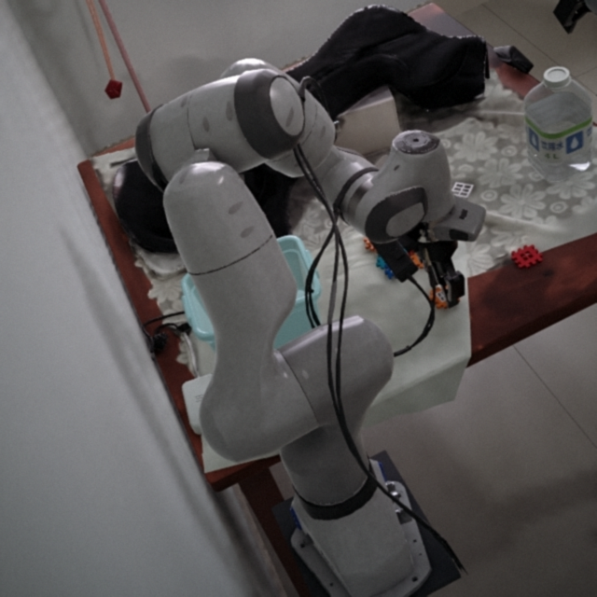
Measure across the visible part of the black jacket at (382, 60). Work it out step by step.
Actual size ≈ 41.9 cm
Edges: (289, 69), (487, 50)
Size in pixels = √((487 − 289)² + (69 − 50)²) = 199 px
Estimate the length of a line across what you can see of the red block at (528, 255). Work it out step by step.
Actual size ≈ 4.8 cm
Edges: (515, 262), (538, 251)
Size in pixels = √((538 − 515)² + (262 − 251)²) = 25 px
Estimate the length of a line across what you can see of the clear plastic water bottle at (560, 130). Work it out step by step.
Actual size ≈ 12.1 cm
Edges: (525, 132), (592, 129)
Size in pixels = √((592 − 525)² + (132 − 129)²) = 67 px
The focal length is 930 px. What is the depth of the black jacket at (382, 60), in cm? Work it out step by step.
Depth = focal length × actual size / size in pixels = 930 × 41.9 / 199 = 195.8 cm
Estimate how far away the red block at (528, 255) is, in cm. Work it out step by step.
Depth = focal length × actual size / size in pixels = 930 × 4.8 / 25 = 178.6 cm
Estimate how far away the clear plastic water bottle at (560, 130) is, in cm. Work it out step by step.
Depth = focal length × actual size / size in pixels = 930 × 12.1 / 67 = 168.0 cm
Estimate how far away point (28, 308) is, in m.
0.690
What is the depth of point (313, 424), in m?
1.123
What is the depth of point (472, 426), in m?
2.439
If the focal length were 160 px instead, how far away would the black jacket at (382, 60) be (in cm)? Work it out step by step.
Depth = focal length × actual size / size in pixels = 160 × 41.9 / 199 = 33.7 cm
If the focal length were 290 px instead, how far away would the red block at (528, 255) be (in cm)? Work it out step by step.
Depth = focal length × actual size / size in pixels = 290 × 4.8 / 25 = 55.7 cm
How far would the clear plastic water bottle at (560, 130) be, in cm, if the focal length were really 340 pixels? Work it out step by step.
Depth = focal length × actual size / size in pixels = 340 × 12.1 / 67 = 61.4 cm
